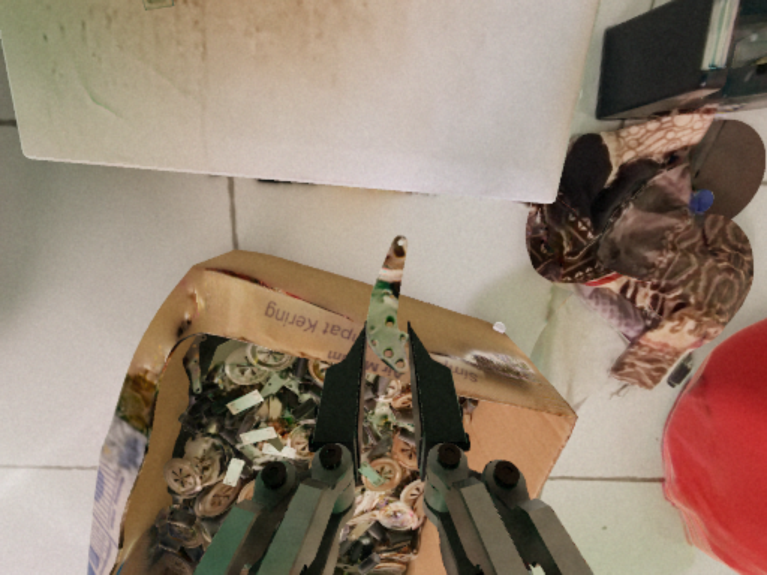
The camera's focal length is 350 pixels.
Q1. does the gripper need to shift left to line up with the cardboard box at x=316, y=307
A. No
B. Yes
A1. B. Yes

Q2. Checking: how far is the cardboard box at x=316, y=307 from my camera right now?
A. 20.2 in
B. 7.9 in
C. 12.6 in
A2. B. 7.9 in

